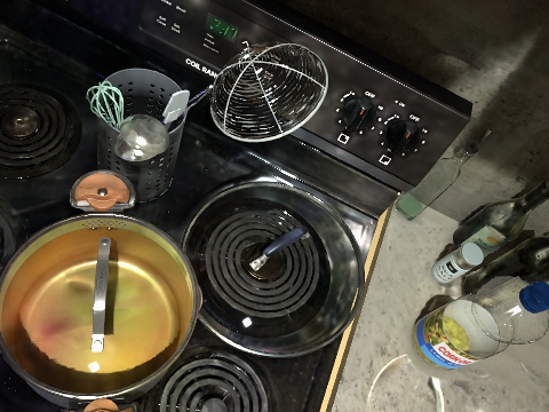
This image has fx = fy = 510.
The depth of the stove knob seen at 408,129 is 72 centimeters.
As far as I can tell, the clear bottle seen at 516,316 is 69 centimeters from the camera.
Taking depth into account, the dark bottle seen at 499,223 and the mesh strainer skimmer seen at 222,73 are 58 centimeters apart.
The mesh strainer skimmer seen at 222,73 has a depth from the camera of 63 centimeters.
The camera depth at the spot at 244,396 is 72 centimeters.
The estimated depth of the cooking pot seen at 92,191 from the camera is 65 centimeters.
The range from the camera to the dark bottle seen at 499,223 is 91 centimeters.
Seen from the camera, of the spot at 333,1 and the spot at 493,208 the further one is the spot at 493,208.
